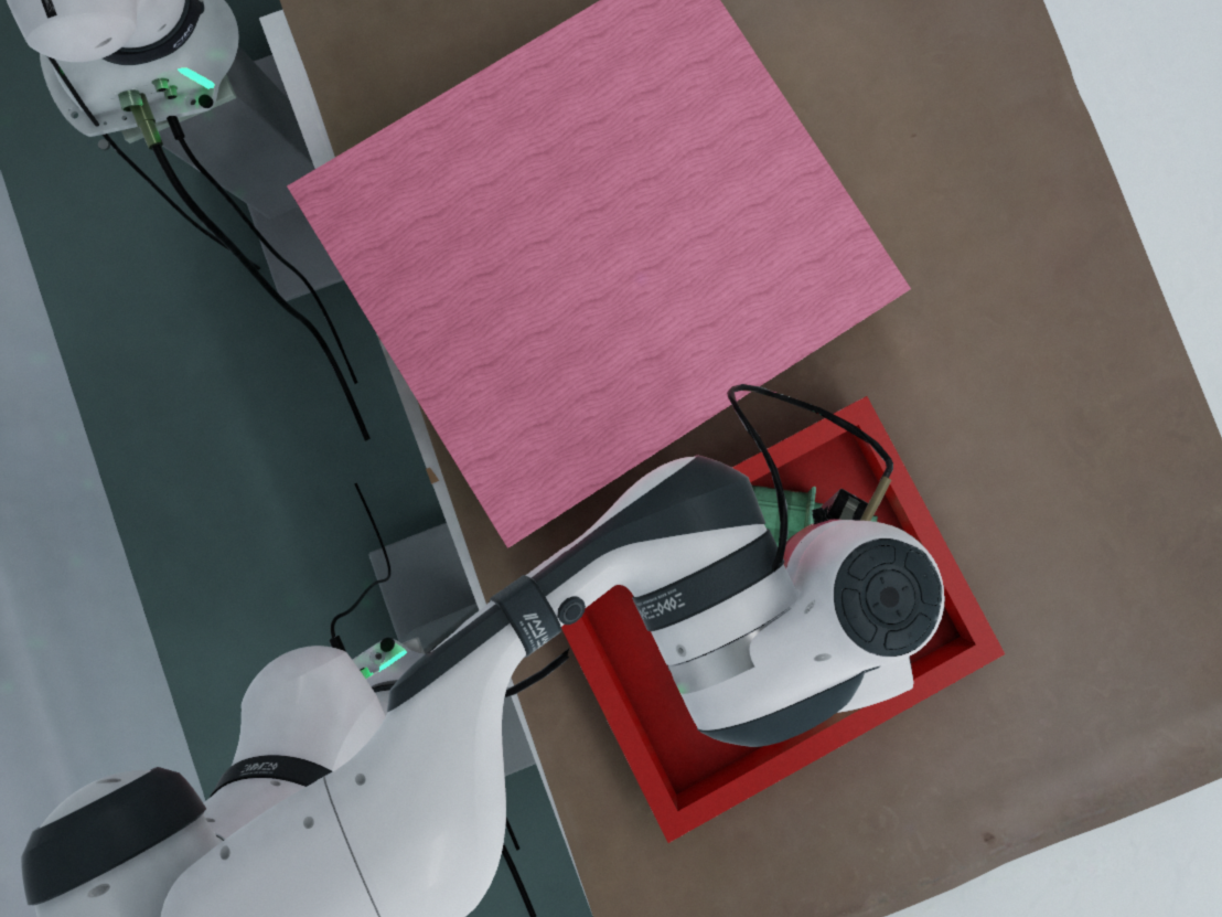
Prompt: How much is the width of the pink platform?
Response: 1.6 ft

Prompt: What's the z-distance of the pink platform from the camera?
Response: 4.4 ft

